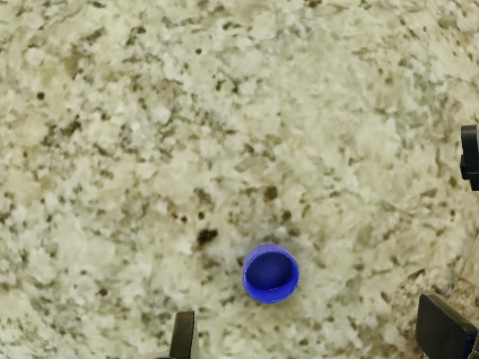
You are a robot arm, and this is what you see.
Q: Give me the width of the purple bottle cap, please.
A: Around 3.0cm across.
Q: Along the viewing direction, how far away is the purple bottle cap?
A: I'd say 23.2cm.
